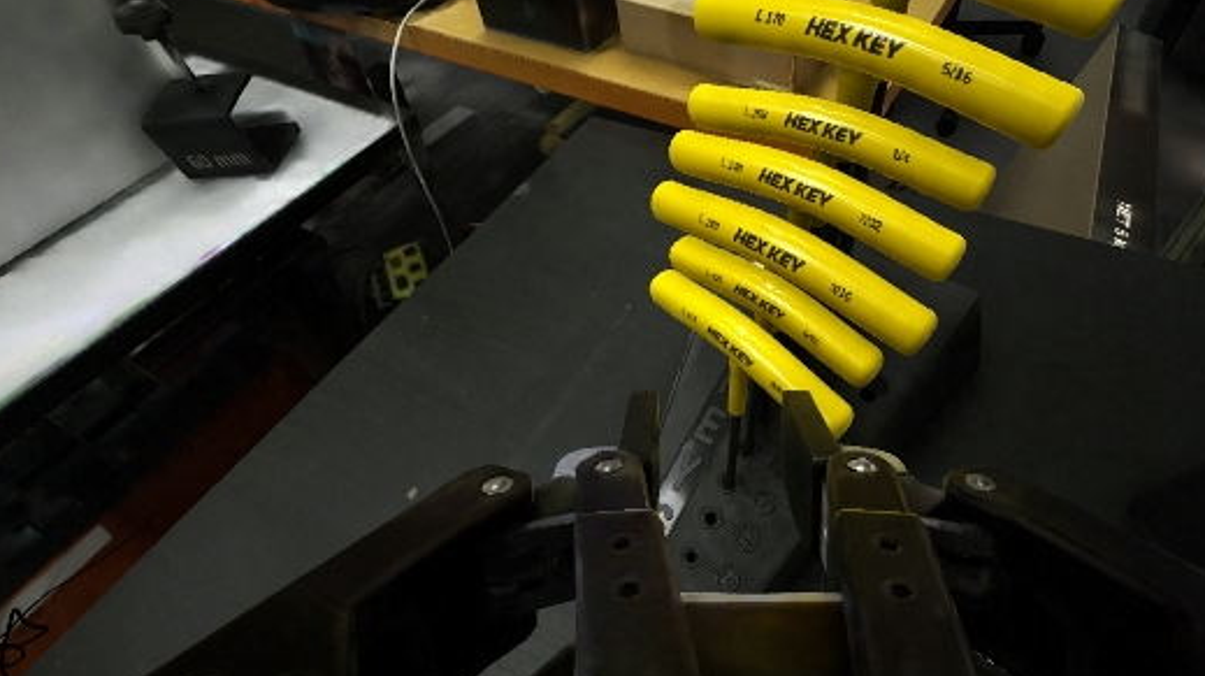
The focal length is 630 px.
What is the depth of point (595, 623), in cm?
6.8
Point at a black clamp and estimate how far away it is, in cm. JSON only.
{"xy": [198, 142], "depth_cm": 57.3}
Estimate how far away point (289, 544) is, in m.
0.281
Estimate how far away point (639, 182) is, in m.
0.447
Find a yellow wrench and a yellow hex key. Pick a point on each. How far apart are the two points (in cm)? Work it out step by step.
Yellow wrench: at (676, 300), depth ≈ 20.7 cm
Yellow hex key: at (895, 54), depth ≈ 19.0 cm
Offset across the image ≈ 10.0 cm
Depth offset = 20.7 − 19.0 = 1.7 cm
Total distance = √(offset across the image² + depth offset²) = √(10.0² + 1.7²) = 10.1 cm
